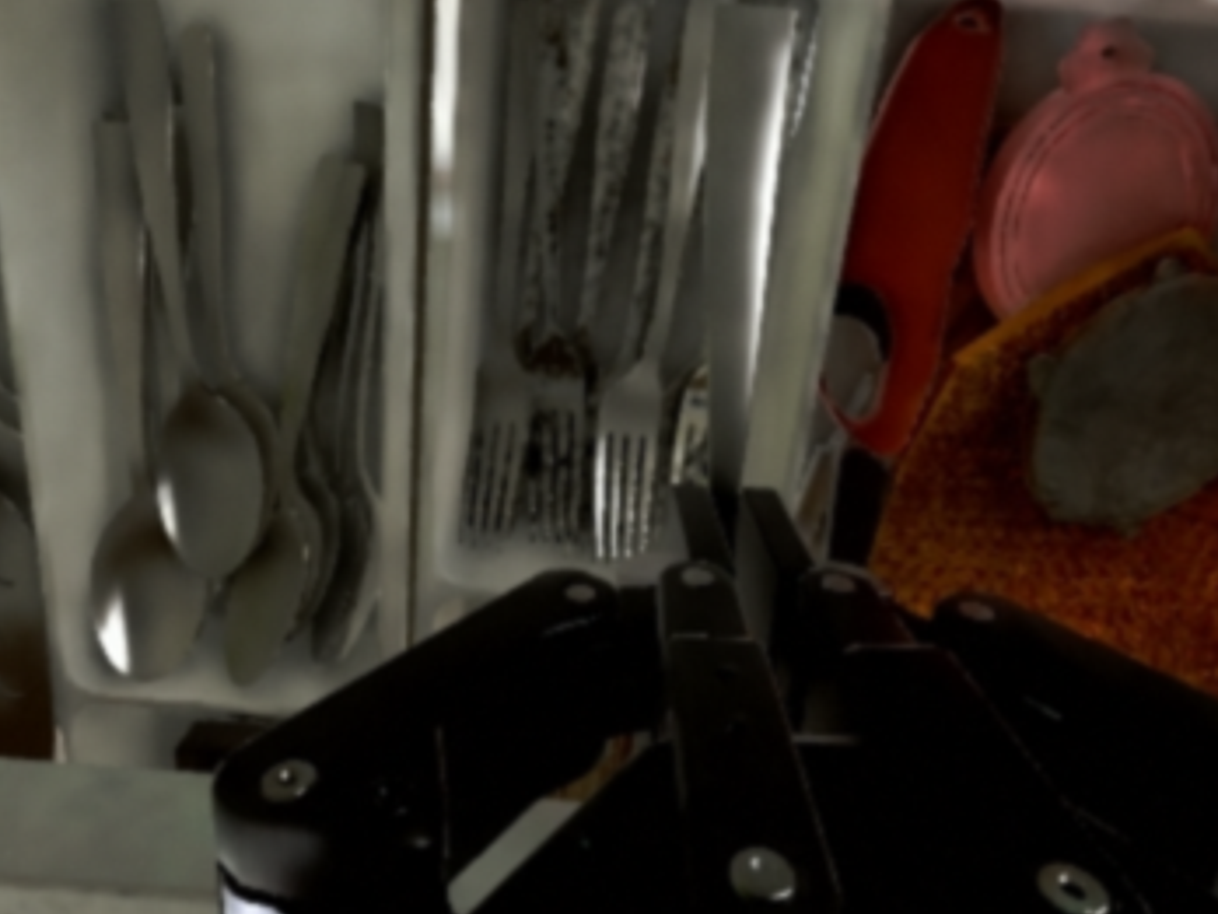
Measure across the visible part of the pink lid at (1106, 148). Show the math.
Physical span: about 8.1 cm
Opposite edges: (980, 196), (1210, 109)
Span in the image = sqrt((1210 - 980)^2 + (196 - 109)^2) = 246 px
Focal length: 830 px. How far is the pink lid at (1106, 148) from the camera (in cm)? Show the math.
Distance from the camera = focal length * physical span / span in the image = 830 * 8.1 / 246 = 27.3 cm
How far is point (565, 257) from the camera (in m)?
0.30
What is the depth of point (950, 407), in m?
0.28
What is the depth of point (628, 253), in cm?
29.8
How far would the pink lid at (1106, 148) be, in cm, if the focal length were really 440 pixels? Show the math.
Distance from the camera = focal length * physical span / span in the image = 440 * 8.1 / 246 = 14.5 cm
